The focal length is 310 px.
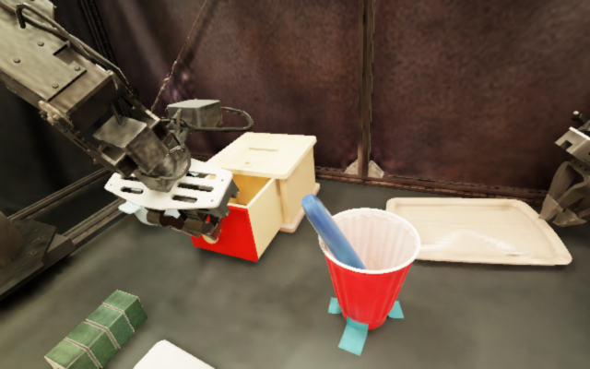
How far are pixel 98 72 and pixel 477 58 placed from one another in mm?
485

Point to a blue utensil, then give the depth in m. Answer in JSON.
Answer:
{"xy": [316, 210], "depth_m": 0.289}

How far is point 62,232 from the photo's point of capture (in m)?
0.57

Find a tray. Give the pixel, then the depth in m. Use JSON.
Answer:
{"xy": [457, 218], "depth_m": 0.491}

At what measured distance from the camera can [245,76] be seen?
0.62 m

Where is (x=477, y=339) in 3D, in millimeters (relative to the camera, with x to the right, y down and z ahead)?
(190, 161, 323)

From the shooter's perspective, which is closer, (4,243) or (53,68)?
(53,68)

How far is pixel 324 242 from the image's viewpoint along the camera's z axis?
308 millimetres

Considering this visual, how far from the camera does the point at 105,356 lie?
333 millimetres

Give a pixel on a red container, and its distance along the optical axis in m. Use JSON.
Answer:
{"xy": [370, 228], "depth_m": 0.354}

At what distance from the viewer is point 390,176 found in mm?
597

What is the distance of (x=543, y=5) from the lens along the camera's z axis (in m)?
0.40

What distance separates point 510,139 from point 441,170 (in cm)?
11.3

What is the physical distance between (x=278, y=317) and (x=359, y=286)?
127 millimetres

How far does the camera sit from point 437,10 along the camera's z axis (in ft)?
1.47

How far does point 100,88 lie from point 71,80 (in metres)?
0.02

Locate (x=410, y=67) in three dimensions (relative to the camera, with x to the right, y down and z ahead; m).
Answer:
(0.186, -0.188, 0.498)

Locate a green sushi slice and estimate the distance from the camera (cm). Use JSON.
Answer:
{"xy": [120, 325], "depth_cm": 34.5}

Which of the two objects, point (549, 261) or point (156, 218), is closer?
point (156, 218)

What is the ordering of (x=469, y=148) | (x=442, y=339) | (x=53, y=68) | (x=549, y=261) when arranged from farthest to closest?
(x=469, y=148) > (x=549, y=261) > (x=442, y=339) > (x=53, y=68)

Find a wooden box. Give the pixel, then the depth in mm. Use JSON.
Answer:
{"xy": [250, 160], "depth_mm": 497}

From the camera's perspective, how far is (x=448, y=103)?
50.2cm
